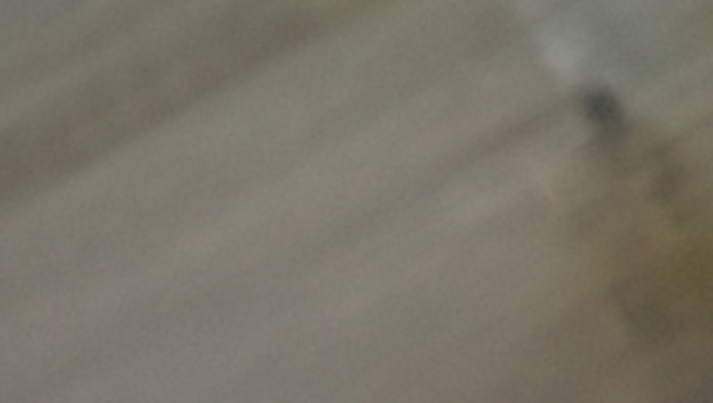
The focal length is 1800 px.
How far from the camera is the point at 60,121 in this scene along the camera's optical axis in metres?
0.14

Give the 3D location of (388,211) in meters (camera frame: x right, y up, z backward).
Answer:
(0.002, -0.001, -0.137)

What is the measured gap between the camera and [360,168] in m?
0.14

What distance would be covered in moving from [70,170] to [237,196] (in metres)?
0.01

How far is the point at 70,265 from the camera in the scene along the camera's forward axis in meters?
0.14

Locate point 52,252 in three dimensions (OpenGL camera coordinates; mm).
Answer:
(-23, -4, -137)

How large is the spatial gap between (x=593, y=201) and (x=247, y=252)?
2.7cm

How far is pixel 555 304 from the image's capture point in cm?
13.6

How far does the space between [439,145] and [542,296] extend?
0.046 ft

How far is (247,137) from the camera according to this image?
139mm

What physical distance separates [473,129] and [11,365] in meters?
0.04

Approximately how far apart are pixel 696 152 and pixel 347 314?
0.03 metres

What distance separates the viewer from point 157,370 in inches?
5.32

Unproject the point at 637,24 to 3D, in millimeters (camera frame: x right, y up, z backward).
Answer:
(22, 14, -140)

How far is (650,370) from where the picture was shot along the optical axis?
0.440 ft

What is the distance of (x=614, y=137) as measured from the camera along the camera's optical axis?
0.453 ft

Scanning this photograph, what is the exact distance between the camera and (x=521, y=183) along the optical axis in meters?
0.14
